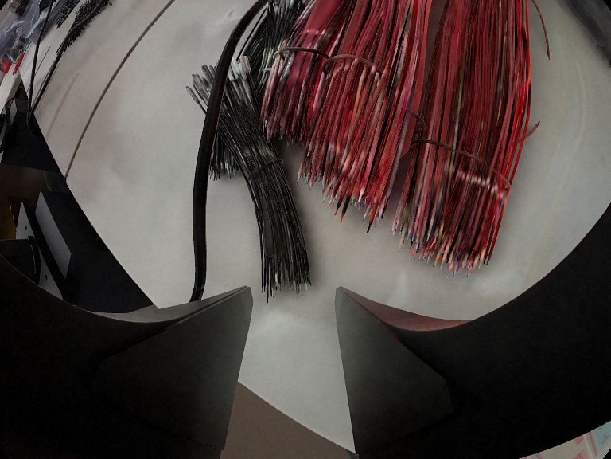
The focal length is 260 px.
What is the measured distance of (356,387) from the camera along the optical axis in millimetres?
69

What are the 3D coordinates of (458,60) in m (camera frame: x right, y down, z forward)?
(0.088, -0.097, 0.109)

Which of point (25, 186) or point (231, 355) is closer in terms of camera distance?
point (231, 355)

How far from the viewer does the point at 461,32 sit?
107 mm

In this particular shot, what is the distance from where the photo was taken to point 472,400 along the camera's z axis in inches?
0.76

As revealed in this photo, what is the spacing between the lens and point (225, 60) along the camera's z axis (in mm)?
94

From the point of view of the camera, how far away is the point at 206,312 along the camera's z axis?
0.206ft

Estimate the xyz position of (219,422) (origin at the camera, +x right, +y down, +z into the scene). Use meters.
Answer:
(-0.028, 0.062, 0.064)

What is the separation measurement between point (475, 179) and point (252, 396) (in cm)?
117.5

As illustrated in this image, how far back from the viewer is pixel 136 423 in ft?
0.095

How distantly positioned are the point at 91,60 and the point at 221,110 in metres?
0.282

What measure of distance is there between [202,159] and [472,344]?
9.7cm

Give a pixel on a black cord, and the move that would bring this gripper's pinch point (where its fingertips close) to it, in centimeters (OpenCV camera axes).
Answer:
(197, 243), offset (-3.9, -2.4, -1.4)

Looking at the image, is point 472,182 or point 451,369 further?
point 472,182

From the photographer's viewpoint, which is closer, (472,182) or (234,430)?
(472,182)

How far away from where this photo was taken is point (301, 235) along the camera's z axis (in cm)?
13.7

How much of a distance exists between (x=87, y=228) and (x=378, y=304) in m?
0.351

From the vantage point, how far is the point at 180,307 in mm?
61
